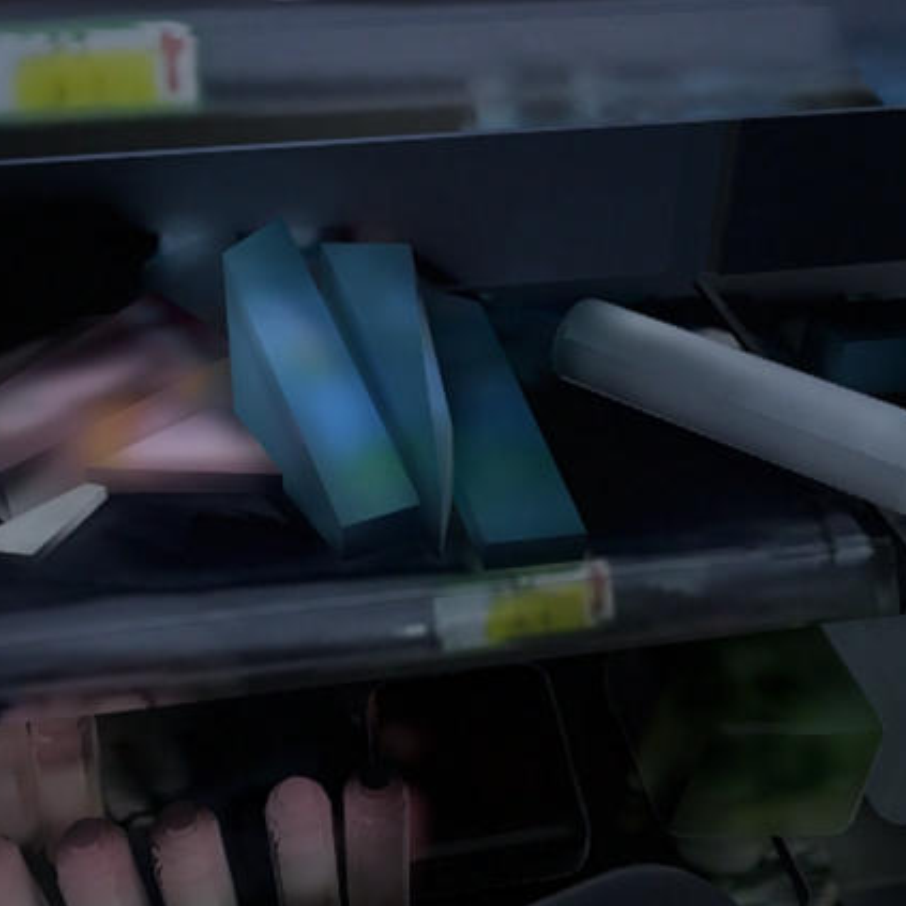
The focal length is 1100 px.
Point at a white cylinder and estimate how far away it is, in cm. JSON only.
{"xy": [703, 375], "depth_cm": 62.3}
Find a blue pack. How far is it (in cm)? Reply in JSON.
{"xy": [273, 335], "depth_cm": 58.1}
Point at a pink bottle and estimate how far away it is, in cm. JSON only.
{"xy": [371, 866], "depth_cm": 65.7}
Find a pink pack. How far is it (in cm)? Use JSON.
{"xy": [95, 405], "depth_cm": 60.7}
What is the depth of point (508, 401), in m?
0.622
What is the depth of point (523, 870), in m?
0.714
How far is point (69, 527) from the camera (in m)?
0.577
